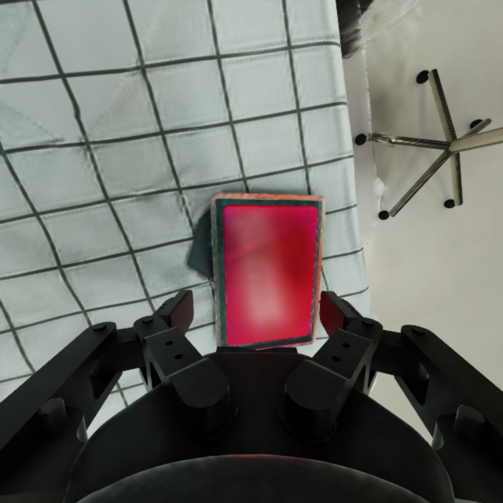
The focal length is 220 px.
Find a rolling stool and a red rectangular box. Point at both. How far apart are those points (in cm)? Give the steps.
Rolling stool: pixel (453, 144), depth ≈ 77.6 cm
Red rectangular box: pixel (266, 257), depth ≈ 16.1 cm
Difference across the image ≈ 81.5 cm
Depth difference = 77.6 − 16.1 = 61.5 cm
Total distance = √(difference across the image² + depth difference²) = √(81.5² + 61.5²) = 102.1 cm
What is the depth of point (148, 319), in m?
0.098
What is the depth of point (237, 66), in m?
0.142
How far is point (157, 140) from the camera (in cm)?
14.6
